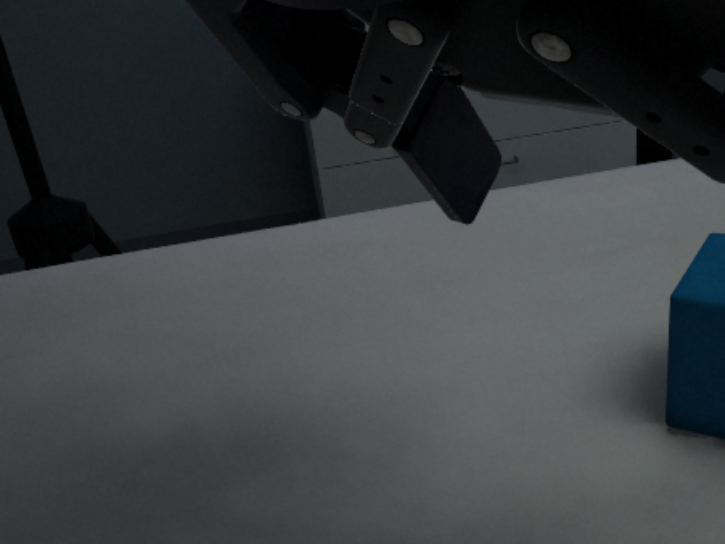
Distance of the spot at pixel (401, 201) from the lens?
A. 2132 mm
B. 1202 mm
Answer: A
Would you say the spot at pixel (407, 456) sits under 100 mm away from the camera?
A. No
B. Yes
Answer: A
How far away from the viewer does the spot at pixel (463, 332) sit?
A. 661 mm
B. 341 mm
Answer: B
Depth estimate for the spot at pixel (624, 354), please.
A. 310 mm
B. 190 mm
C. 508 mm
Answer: A
